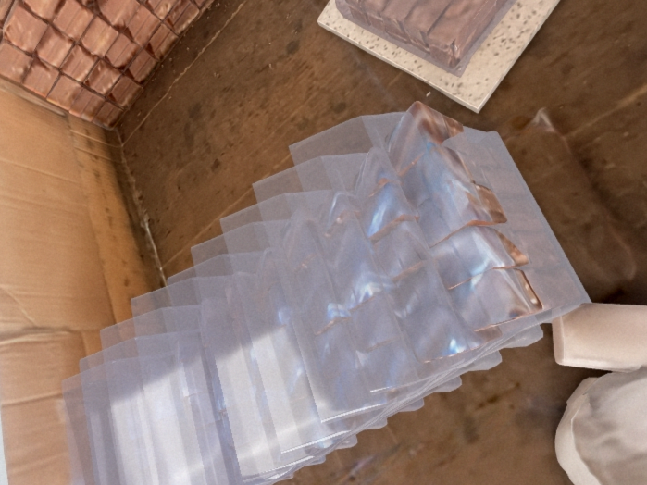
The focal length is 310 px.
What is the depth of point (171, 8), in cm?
48.4
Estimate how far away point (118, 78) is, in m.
0.52
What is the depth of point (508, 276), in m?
0.18
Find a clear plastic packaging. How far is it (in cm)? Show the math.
Position in the image: (399, 205)
Opposite edges: (399, 112), (483, 355)
Size in pixels = sqrt((483 - 399)^2 + (355 - 112)^2) = 257 px
Real size ≈ 16.2 cm
Depth = focal length * real size / size in pixels = 310 * 16.2 / 257 = 19.5 cm
